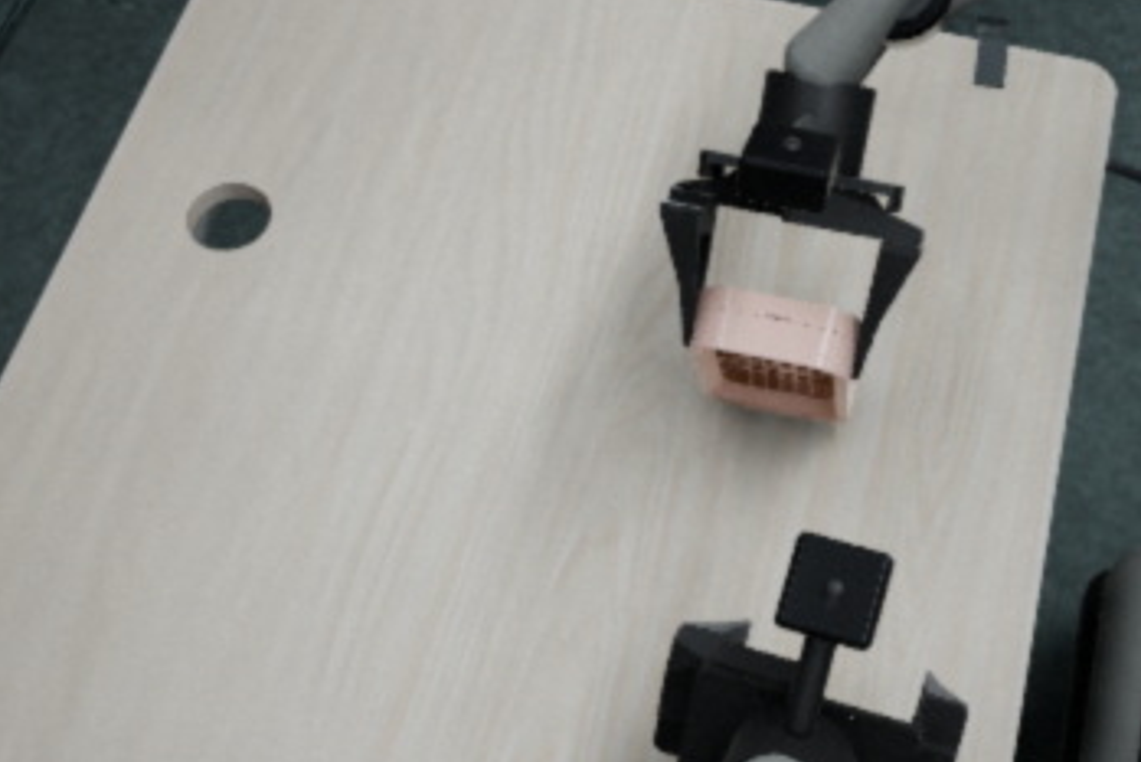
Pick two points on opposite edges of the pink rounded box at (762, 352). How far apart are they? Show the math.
True size ≈ 8.2 cm
Edge pixels: (693, 339), (852, 369)
Apparent size = √((852 − 693)² + (369 − 339)²) = 162 px
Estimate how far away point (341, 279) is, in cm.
102.2
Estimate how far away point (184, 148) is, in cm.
106.0
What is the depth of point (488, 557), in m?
0.944
